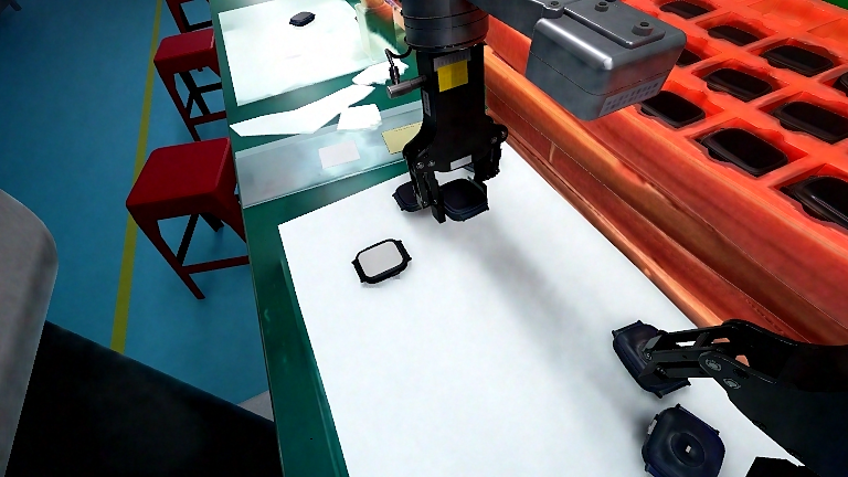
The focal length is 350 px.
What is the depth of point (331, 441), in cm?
27.9
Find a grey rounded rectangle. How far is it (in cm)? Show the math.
Location: (378, 255)
Edges: (362, 267), (398, 250)
Size in pixels = √((398 - 362)² + (267 - 250)²) = 40 px
True size ≈ 4.1 cm
Distance from the camera = focal length × true size / size in pixels = 350 × 4.1 / 40 = 35.9 cm
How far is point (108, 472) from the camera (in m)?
0.173
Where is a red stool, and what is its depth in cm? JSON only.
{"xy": [197, 171], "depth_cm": 98.1}
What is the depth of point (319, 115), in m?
0.560
